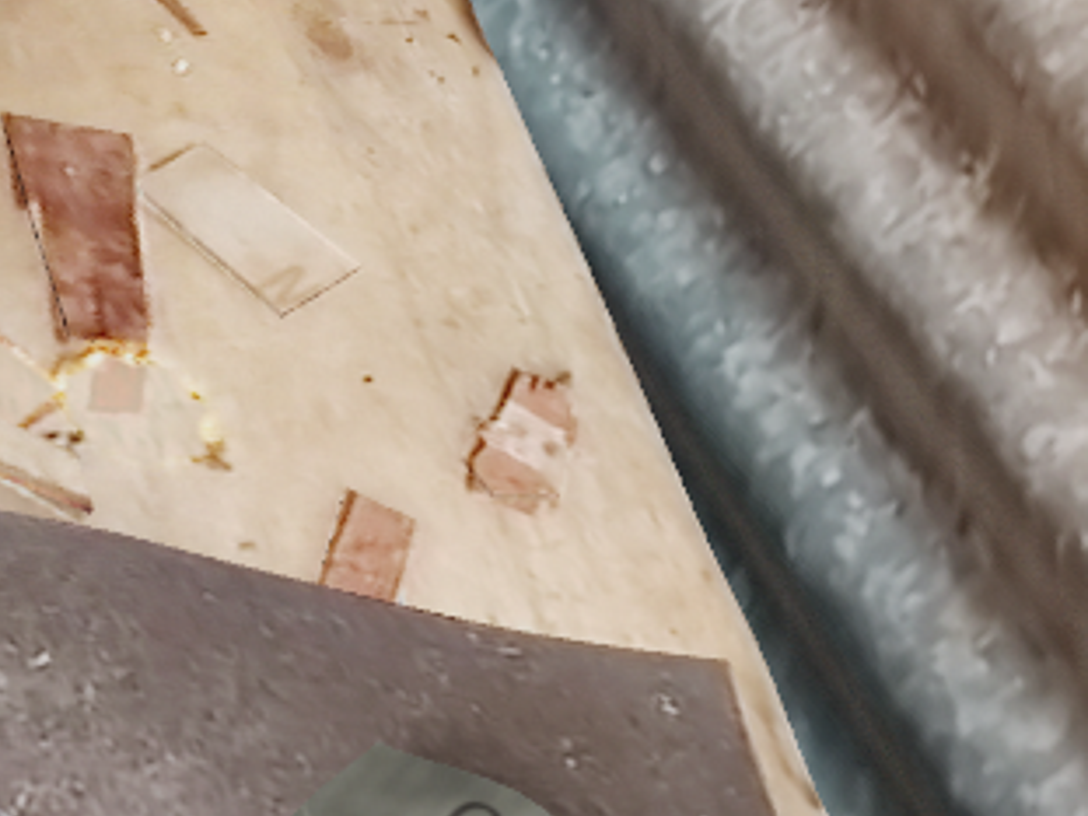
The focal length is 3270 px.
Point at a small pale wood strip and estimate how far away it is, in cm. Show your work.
Location: (281, 250)
Edges: (165, 168), (325, 294)
Size in the image = √((325 − 165)² + (294 − 168)²) = 204 px
True size ≈ 4.5 cm
Depth = focal length × true size / size in the image = 3270 × 4.5 / 204 = 72.1 cm
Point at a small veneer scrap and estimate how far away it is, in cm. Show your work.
Location: (537, 450)
Edges: (483, 419), (566, 461)
Size in the image = √((566 − 483)² + (461 − 419)²) = 93 px
True size ≈ 1.9 cm
Depth = focal length × true size / size in the image = 3270 × 1.9 / 93 = 66.8 cm
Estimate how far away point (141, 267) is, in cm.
66.9
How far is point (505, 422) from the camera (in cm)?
66.9
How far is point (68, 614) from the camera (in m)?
0.575
